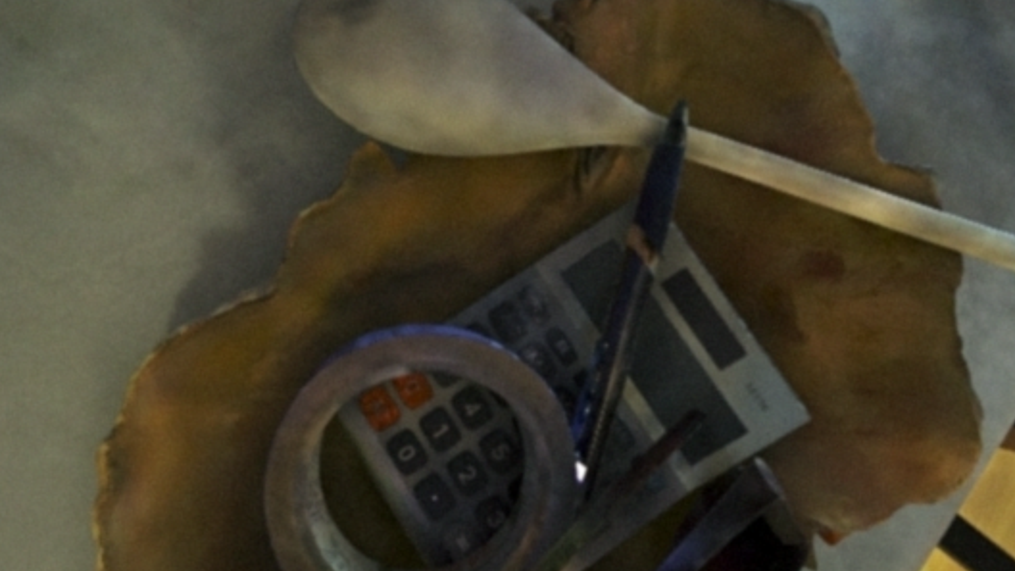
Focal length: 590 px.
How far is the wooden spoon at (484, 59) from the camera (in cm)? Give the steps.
Physical size ≈ 5.6 cm
Edges: (437, 155), (513, 3)
Apparent size = √((513 - 437)² + (155 - 3)²) = 170 px
Distance from the camera = focal length × physical size / apparent size = 590 × 5.6 / 170 = 19.4 cm
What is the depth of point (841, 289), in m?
0.22
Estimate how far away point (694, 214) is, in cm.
23.4
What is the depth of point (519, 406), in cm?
18.3
